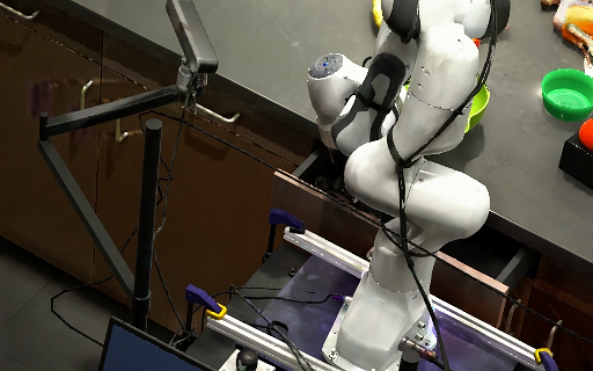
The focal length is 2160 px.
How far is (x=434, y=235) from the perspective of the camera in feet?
12.02

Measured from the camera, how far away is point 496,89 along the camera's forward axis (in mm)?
4316

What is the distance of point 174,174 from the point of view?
456.2 cm

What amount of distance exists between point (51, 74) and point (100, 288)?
58.7 centimetres

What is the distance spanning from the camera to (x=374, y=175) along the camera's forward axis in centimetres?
364.7

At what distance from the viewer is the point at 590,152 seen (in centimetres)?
409.5

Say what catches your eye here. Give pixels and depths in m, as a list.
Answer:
- small green bowl (563, 92): 4.325 m

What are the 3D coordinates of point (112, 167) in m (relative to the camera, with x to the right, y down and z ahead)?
(-0.396, -0.039, 4.665)

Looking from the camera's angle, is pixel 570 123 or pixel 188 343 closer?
pixel 188 343

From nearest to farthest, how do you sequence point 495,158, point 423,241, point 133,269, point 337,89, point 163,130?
point 423,241 → point 337,89 → point 495,158 → point 163,130 → point 133,269

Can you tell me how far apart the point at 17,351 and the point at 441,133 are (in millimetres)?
1668

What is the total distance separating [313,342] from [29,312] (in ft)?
4.24

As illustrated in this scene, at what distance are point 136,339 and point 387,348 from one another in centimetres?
55.4

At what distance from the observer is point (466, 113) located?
3.57 metres

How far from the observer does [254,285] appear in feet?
13.11

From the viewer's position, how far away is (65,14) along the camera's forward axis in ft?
14.64

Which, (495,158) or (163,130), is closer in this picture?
(495,158)

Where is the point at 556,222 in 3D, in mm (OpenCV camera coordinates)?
(488, 68, 4063)
